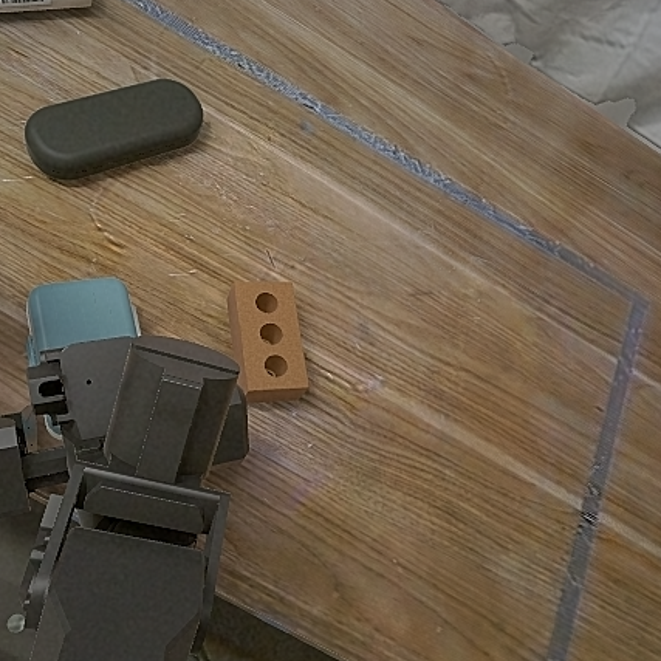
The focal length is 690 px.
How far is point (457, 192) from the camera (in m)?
0.75
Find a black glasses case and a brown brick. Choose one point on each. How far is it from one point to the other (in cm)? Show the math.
Black glasses case: pixel (107, 144), depth ~ 59.2 cm
Brown brick: pixel (273, 318), depth ~ 58.1 cm
Offset in the image plane ~ 20.8 cm
Depth offset = 59.2 - 58.1 = 1.1 cm
Distance = sqrt(offset in the image plane**2 + depth offset**2) = sqrt(20.8**2 + 1.1**2) = 20.8 cm
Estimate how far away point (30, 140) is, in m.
0.57
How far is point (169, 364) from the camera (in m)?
0.34
